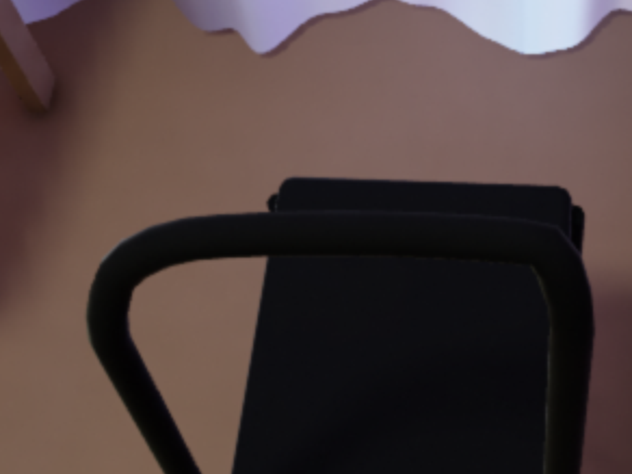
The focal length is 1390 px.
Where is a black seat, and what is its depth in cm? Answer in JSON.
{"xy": [392, 375], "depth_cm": 85.6}
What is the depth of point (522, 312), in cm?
86.6
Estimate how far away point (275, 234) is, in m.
0.523
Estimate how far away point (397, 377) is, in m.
0.855
